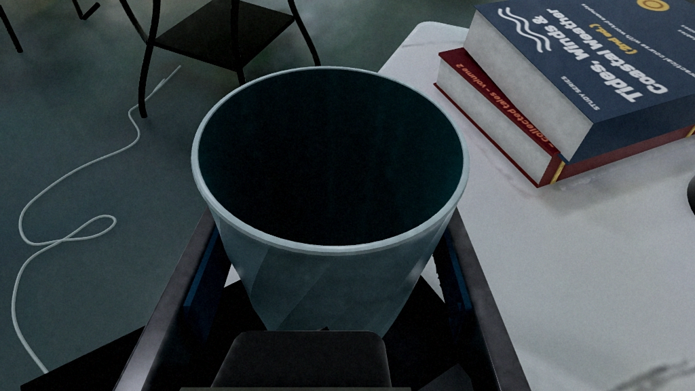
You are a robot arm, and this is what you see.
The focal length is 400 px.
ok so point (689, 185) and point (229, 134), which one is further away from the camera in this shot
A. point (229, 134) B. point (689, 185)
B
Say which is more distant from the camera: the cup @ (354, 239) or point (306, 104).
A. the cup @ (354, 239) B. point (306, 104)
A
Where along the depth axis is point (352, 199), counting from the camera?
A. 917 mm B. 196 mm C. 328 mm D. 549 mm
B
